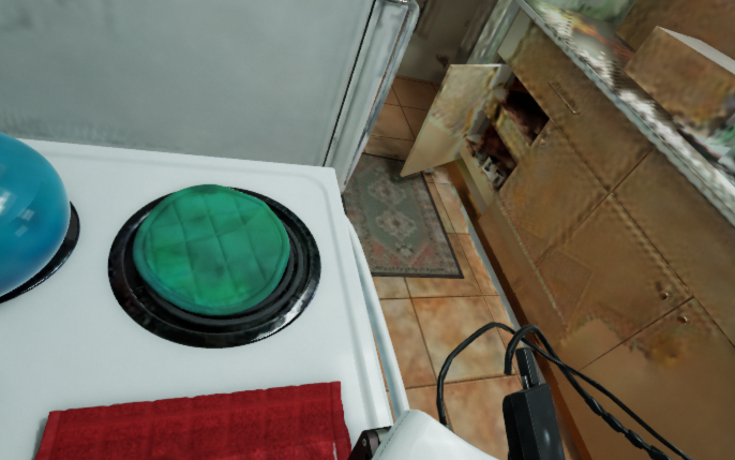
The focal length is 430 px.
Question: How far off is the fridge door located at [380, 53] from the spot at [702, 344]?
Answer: 1.11 meters

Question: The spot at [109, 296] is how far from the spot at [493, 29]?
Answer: 1.88 meters

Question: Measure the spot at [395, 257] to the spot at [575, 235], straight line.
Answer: 0.73 meters

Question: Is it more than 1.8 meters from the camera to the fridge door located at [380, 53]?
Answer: nope

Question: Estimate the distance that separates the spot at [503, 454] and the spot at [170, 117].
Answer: 1.42 meters

